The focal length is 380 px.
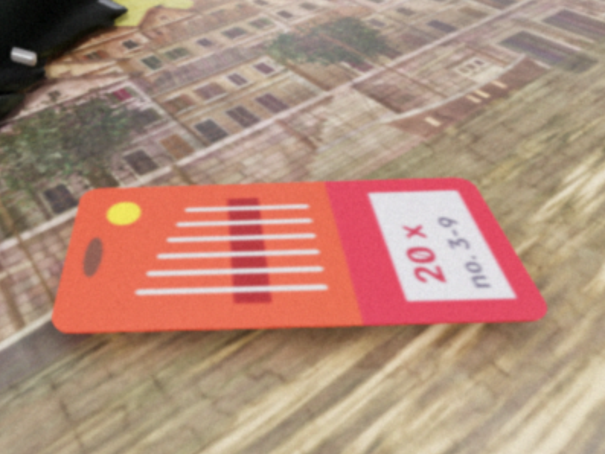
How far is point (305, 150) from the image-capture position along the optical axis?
0.384ft

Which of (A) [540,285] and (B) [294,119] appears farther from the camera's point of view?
(B) [294,119]

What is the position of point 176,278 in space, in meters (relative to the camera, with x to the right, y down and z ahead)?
(-0.027, 0.011, 0.071)

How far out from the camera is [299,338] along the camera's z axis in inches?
2.98

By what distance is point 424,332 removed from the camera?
83 mm

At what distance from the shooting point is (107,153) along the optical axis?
10.3 centimetres

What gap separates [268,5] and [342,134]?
93 millimetres

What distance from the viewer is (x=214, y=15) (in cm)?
17.0

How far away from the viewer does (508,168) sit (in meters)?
0.124

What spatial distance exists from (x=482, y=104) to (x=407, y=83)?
0.024 meters

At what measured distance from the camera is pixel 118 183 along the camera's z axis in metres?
0.096

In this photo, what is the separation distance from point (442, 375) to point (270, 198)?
0.050 meters

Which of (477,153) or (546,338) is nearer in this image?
(546,338)

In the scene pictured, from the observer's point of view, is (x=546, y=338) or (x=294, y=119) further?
(x=294, y=119)

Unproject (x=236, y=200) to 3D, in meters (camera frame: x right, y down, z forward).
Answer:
(-0.017, -0.006, 0.089)

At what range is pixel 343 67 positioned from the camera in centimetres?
15.1

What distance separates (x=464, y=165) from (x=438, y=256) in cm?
4.3
